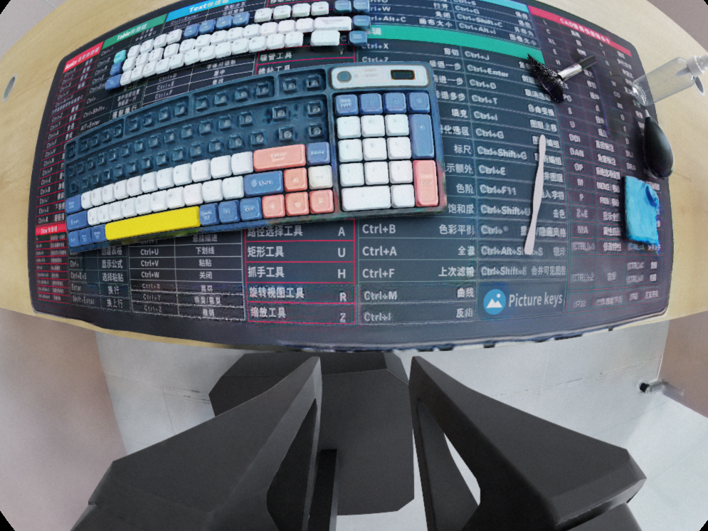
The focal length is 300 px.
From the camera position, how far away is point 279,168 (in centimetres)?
21.9

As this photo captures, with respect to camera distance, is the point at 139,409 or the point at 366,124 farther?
the point at 139,409

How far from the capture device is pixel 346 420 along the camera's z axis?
2.569ft

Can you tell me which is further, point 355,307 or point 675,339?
point 675,339

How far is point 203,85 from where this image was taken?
9.18 inches

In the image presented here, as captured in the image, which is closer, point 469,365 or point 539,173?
point 539,173

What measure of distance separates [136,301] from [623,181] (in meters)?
0.536

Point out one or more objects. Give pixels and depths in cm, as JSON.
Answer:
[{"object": "spray bottle", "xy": [646, 87], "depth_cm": 19.5}, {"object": "fan brush", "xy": [548, 78], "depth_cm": 22.0}, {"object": "backslash keycap", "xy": [318, 38], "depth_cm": 21.9}, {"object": "blue cloth", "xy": [638, 212], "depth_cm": 22.5}]

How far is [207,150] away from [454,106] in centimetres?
21.9

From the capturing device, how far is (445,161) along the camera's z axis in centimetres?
23.6

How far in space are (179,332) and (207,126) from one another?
19.1 centimetres

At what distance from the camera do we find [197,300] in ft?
0.811

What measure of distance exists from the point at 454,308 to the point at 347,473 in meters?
0.843

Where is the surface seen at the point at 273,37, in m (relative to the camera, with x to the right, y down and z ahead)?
(-0.077, -0.215, 0.219)

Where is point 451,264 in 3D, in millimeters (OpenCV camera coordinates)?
(82, -1, 242)

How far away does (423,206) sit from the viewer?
22.8 cm

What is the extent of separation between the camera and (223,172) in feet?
0.705

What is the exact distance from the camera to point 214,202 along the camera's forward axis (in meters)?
0.227
